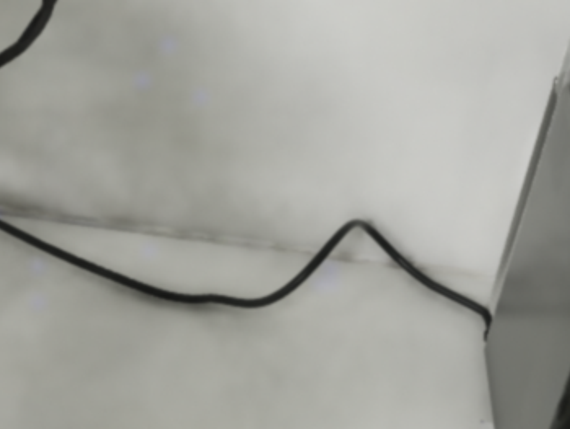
### Find the depth of the point at (435,38).
[a] 39.5 cm
[b] 82.3 cm
[b]

### Find the distance between the point at (157,331) and the camera.
[a] 85.7 cm
[b] 169.3 cm
[a]

### How far from the point at (435,38) is the point at (464,428)?
[a] 25.9 cm
[b] 43.9 cm
[c] 15.3 cm
[a]

